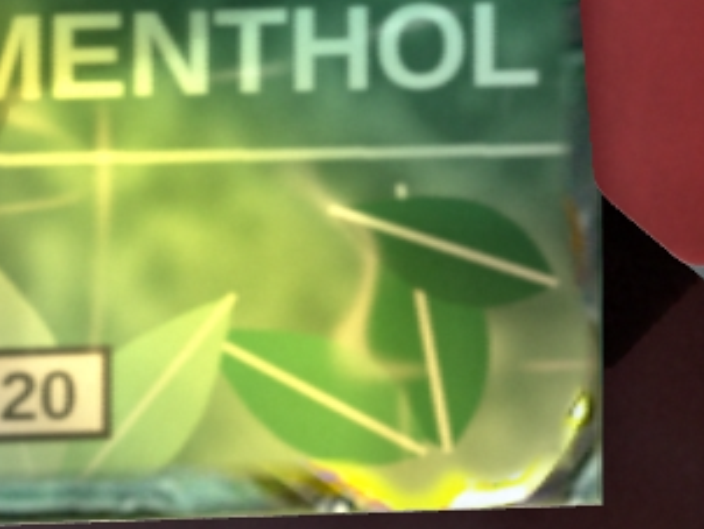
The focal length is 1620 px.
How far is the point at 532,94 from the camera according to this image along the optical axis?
0.451 feet

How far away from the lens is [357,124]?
136 mm

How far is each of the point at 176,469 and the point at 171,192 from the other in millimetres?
23

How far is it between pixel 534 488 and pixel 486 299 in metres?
0.016

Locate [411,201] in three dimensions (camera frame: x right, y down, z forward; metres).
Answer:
(0.005, -0.005, 0.136)

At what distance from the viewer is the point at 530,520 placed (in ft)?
0.572

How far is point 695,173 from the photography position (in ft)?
0.390

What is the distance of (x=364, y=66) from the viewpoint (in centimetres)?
13.6

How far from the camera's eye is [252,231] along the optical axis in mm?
135

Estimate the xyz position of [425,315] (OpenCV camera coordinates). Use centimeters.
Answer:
(0.6, 0.4, 13.6)

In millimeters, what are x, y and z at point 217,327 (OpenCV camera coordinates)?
(-11, 5, 135)

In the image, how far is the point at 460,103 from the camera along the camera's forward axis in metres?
0.137

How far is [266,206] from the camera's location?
13.5 centimetres

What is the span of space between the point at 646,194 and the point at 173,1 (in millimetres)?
42

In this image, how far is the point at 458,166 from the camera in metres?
0.137
